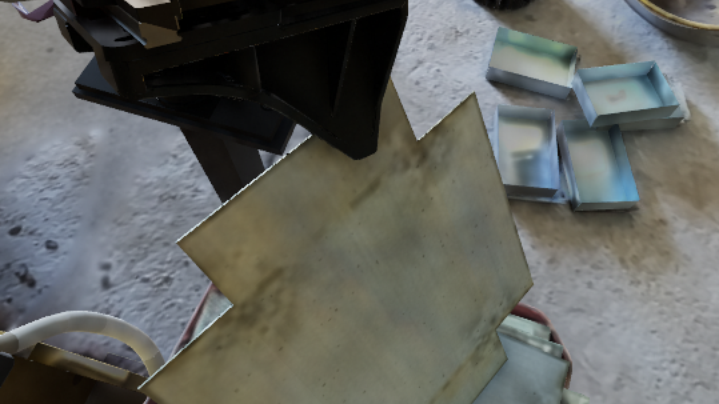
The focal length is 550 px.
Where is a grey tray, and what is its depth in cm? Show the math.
Pixel: (622, 94)
Edges: (577, 99), (669, 86)
Span in the image = √((669 − 577)² + (99 − 86)²) = 93 px
Actual span ≈ 20.3 cm
Depth = focal length × actual span / span in the image = 550 × 20.3 / 93 = 120.1 cm
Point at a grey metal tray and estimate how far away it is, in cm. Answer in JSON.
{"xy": [523, 68], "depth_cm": 127.2}
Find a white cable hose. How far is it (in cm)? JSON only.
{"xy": [12, 340], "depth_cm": 55.7}
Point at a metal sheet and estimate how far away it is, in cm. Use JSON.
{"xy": [316, 324], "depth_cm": 27.7}
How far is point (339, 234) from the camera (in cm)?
26.9
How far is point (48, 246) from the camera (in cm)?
97.4
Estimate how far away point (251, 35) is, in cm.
16.2
